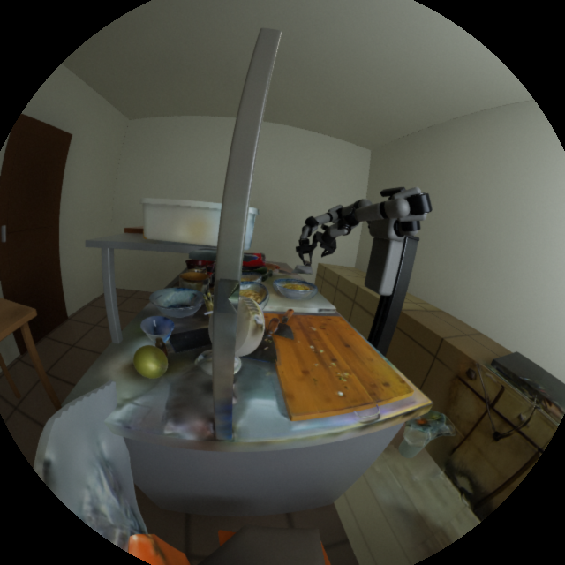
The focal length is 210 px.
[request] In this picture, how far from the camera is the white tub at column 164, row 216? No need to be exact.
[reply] 42 cm.
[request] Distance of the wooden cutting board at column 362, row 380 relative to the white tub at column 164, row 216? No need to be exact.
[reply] 62 cm.
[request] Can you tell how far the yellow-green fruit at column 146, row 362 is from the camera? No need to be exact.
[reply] 36 cm.
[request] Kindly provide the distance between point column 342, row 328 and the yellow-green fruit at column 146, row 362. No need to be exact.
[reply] 65 cm.
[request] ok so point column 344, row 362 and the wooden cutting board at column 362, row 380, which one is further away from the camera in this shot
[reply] Point column 344, row 362.
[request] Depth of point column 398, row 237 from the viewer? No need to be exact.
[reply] 91 cm.
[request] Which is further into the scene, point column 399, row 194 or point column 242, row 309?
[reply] Point column 399, row 194.
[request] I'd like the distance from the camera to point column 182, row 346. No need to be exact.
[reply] 54 cm.
